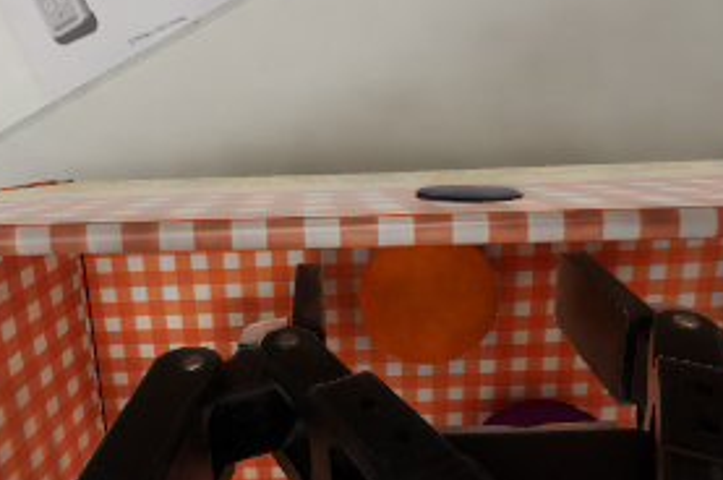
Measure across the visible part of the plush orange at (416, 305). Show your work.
Physical size: about 3.9 cm
Endpoints: (360, 305), (497, 305)
Size in the image = 497 - 360 = 137 px
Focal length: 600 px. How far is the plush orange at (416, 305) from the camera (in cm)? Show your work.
Distance from the camera = focal length * physical size / size in the image = 600 * 3.9 / 137 = 17.1 cm
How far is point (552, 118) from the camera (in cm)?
18.0
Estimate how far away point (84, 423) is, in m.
0.201
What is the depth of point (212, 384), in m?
0.109
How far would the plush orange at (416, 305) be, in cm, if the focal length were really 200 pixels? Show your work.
Distance from the camera = focal length * physical size / size in the image = 200 * 3.9 / 137 = 5.7 cm
